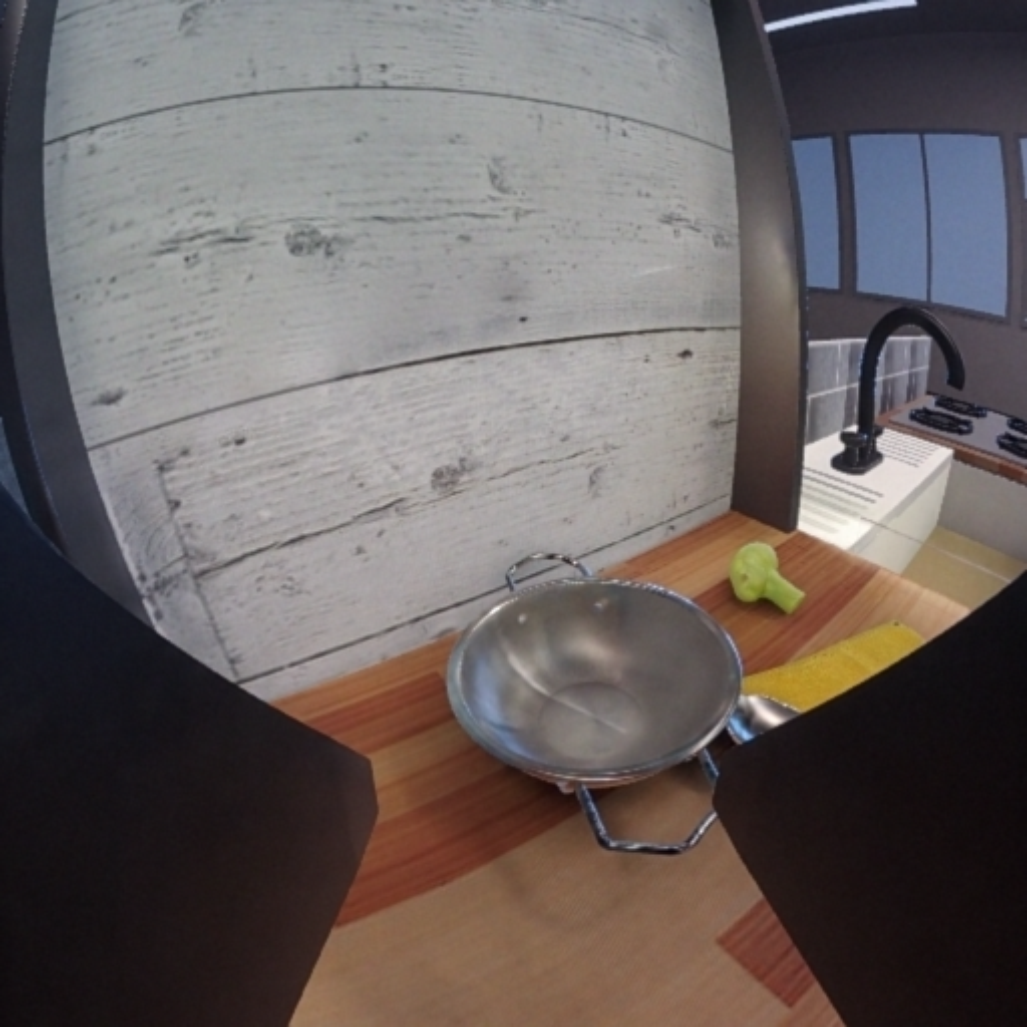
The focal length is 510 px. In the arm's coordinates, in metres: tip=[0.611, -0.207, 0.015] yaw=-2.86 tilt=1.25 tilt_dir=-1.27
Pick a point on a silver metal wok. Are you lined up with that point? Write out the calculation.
Silver metal wok: at (600, 648)
Where the gripper would land, going straight down: (556, 925)
Offset right in the image ≈ 0.024 m
Offset up in the image ≈ 0.109 m
Image right, in the arm's axes = (cos(yaw), sin(yaw)) = (cos(-2.86), sin(-2.86)) = (-0.961, -0.278)
Image up, in the arm's axes = (-sin(yaw), cos(yaw)) = (0.278, -0.961)
Move = offset right · image right + offset up · image up = 0.024 · (-0.961, -0.278) + 0.109 · (0.278, -0.961) = (0.007, -0.111) m
Goal = tip + move = (0.611, -0.207) + (0.007, -0.111) = (0.618, -0.318) m
Distance to move = √(0.007² + (-0.111)²) = 0.111 m
Lined up (within 0.02 m)? 0.111 ≥ 0.02, so no
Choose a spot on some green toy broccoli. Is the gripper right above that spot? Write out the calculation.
Green toy broccoli: at (749, 584)
Where the gripper would land, going straight down: (556, 925)
Offset right in the image ≈ 0.095 m
Offset up in the image ≈ 0.129 m
Image right, in the arm's axes = (cos(yaw), sin(yaw)) = (cos(-2.86), sin(-2.86)) = (-0.961, -0.278)
Image up, in the arm's axes = (-sin(yaw), cos(yaw)) = (0.278, -0.961)
Move = offset right · image right + offset up · image up = 0.095 · (-0.961, -0.278) + 0.129 · (0.278, -0.961) = (-0.055, -0.150) m
Goal = tip + move = (0.611, -0.207) + (-0.055, -0.150) = (0.556, -0.357) m
Distance to move = √((-0.055)² + (-0.150)²) = 0.160 m
Lined up (within 0.02 m)? 0.160 ≥ 0.02, so no
